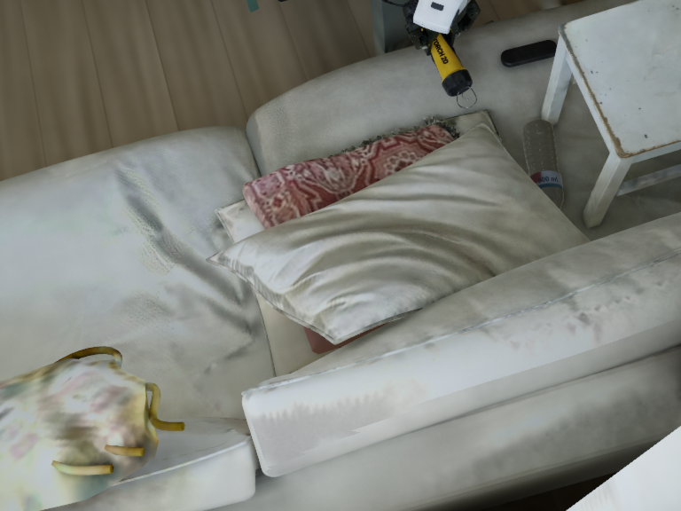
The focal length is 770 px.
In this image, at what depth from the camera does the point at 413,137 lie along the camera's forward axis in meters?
1.451

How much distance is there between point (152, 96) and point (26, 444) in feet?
4.608

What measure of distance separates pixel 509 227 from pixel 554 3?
1.175 m

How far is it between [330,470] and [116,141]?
1415mm

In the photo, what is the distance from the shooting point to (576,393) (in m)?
1.006

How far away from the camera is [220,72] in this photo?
2191 mm

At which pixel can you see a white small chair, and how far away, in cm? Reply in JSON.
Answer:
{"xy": [632, 75], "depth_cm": 124.2}

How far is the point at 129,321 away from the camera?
1.501 m

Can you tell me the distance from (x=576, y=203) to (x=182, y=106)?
1.168 meters

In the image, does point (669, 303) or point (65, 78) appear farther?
point (65, 78)

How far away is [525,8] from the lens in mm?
2166

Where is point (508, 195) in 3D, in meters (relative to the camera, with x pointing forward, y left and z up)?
(1.287, -0.282, 0.100)

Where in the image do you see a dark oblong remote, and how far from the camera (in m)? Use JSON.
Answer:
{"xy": [539, 54], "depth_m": 1.533}

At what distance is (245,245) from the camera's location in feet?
4.075

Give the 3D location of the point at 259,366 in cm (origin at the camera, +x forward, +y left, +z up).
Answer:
(144.2, 15.3, -20.9)

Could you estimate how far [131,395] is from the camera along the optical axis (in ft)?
3.228

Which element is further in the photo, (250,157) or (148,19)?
(148,19)

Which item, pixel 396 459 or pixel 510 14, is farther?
pixel 510 14

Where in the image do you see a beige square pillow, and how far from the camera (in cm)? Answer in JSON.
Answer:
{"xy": [360, 241], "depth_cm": 118.4}

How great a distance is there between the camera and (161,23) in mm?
2292
